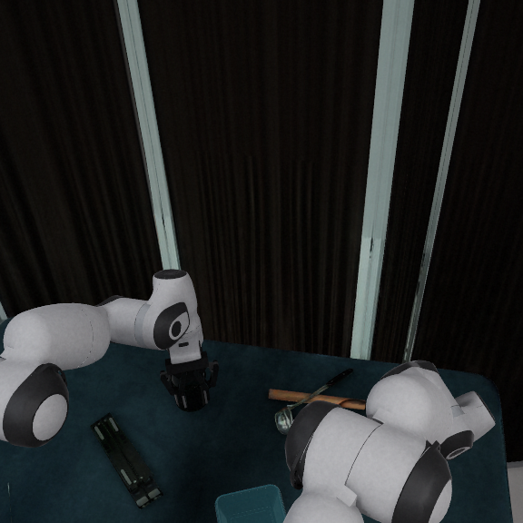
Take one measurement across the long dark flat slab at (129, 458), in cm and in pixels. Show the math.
Physical size ≈ 6.1 cm
Edge pixels: (114, 467), (138, 453)
Size in pixels = sqrt((138 - 114)^2 + (467 - 453)^2) = 28 px
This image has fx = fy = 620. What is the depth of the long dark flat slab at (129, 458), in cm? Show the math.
Distance from the camera = focal length * physical size / size in pixels = 620 * 6.1 / 28 = 135.1 cm
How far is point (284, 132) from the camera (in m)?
1.657
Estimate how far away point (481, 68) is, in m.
1.201
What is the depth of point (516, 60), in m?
1.198
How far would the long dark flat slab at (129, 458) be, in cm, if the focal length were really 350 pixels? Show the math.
Distance from the camera = focal length * physical size / size in pixels = 350 * 6.1 / 28 = 76.2 cm
